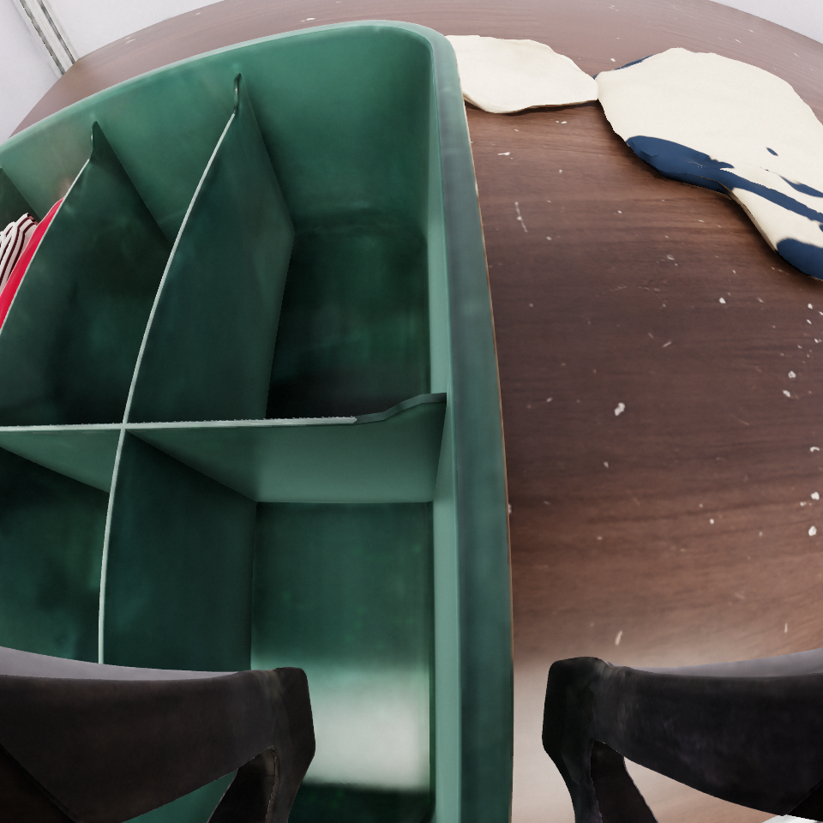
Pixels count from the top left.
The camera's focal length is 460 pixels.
(1) In the wrist cam, what up/down offset separates the end effector's pointing axis from the plain cream slab at [508, 90]?
Solution: 0.238 meters up
(2) Looking through the wrist camera, do I go up or down to face the cream navy slab at [712, 129] head-on?
Solution: up
(3) vertical offset of the spot at [565, 153] from the tool axis in the gripper frame?
Solution: 0.183 meters up
(4) need to line the fingers up with the cream navy slab at [712, 129], which way, left or right?
Solution: right
(5) The spot at [496, 303]: does the gripper go up or down in its camera picture to point straight at it?
Solution: up
(6) Lining up with the spot at [305, 445] — what's the left/right and up/down move for the gripper?
Solution: 0.022 meters left and 0.042 meters up
(7) how far left-right is the plain cream slab at [508, 90] relative to the hand
Solution: 0.048 meters right
(8) What is the lateral distance, with direction, from the gripper tips to the spot at [496, 303]?
Solution: 0.026 meters right
